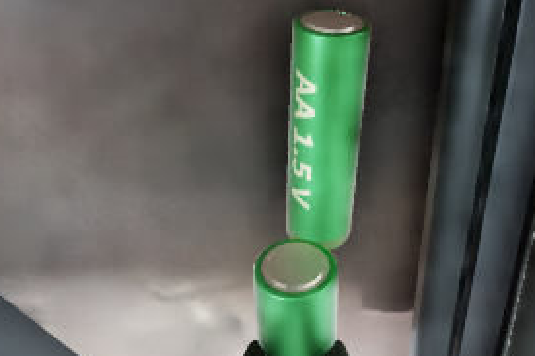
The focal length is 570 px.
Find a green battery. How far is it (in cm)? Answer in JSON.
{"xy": [312, 211], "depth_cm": 11.5}
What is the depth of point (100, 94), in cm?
11.8
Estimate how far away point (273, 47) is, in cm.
11.4
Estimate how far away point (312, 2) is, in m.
0.109
